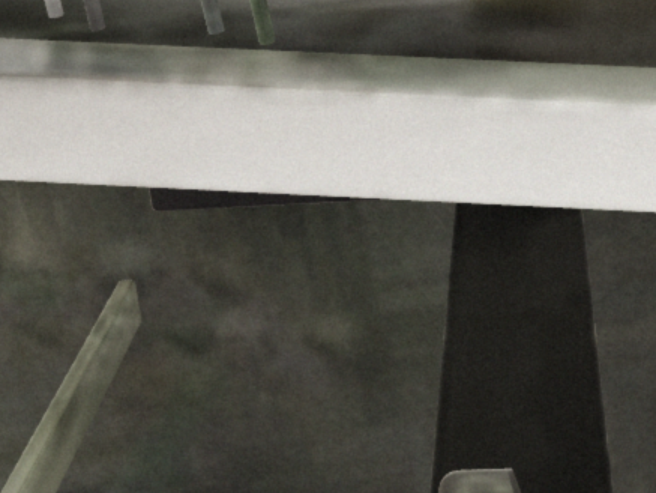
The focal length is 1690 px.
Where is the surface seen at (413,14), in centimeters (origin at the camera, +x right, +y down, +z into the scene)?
(2.0, -5.5, 40.3)

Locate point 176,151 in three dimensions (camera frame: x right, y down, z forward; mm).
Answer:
(-27, -17, 300)

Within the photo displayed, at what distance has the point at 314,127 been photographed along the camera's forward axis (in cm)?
29.6

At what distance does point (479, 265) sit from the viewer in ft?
3.17

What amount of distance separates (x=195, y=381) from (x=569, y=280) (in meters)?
0.56

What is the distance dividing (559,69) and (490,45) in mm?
70

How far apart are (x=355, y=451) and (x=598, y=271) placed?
26.3cm

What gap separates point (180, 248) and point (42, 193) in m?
0.12

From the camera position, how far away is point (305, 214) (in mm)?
1364

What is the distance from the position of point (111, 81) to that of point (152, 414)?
3.824ft

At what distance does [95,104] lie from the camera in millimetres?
299

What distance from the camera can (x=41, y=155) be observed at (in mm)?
303

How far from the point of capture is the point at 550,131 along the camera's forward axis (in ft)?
0.96

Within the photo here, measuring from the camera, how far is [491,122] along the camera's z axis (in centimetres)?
29.2

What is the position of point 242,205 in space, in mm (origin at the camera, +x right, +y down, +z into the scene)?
(-64, -31, 1273)

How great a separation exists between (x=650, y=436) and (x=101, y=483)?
476 millimetres

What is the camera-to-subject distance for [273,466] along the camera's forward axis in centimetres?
145.2

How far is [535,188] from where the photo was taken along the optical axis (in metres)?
0.30
